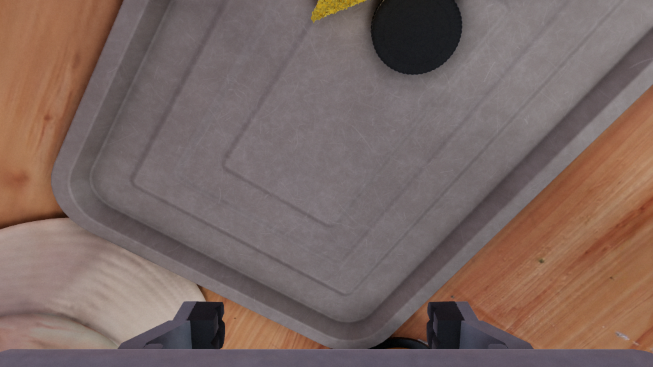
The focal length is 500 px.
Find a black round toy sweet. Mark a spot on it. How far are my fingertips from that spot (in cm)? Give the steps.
Where the fingertips would meet: pixel (325, 316), depth ≈ 19.6 cm
Black round toy sweet: pixel (430, 44), depth ≈ 26.5 cm
Forward = object depth − fingertip depth = 26.5 − 19.6 = 6.9 cm
Right of the fingertips ≈ 5.5 cm
Down from the fingertips ≈ -12.5 cm
Total distance = √(forward² + right² + down²) = √(6.9² + 5.5² + (-12.5)²) = 15.3 cm
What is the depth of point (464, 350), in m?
0.14
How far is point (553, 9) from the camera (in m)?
0.27
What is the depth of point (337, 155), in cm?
31.2
